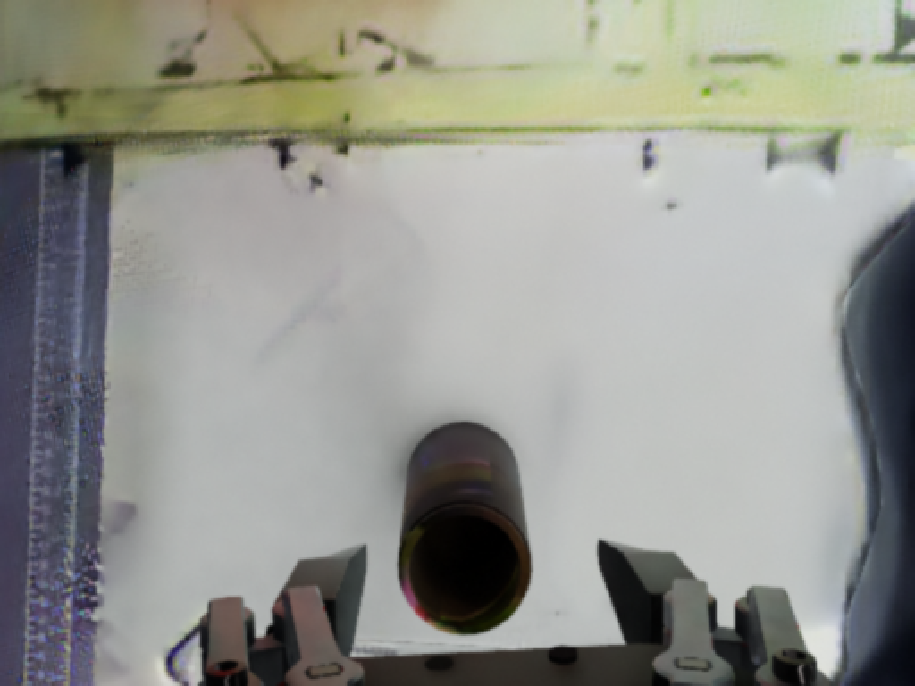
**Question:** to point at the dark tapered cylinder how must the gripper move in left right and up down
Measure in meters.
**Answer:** 0.005 m to the left / 0.000 m up

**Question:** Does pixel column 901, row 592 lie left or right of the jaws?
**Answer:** right

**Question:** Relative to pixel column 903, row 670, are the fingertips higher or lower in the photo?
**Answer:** higher

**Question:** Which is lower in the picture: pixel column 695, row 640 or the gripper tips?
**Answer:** pixel column 695, row 640

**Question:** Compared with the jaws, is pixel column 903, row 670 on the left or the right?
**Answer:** right

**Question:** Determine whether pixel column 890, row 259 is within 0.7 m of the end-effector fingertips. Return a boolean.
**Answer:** true

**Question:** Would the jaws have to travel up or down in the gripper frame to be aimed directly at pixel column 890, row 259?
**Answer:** up

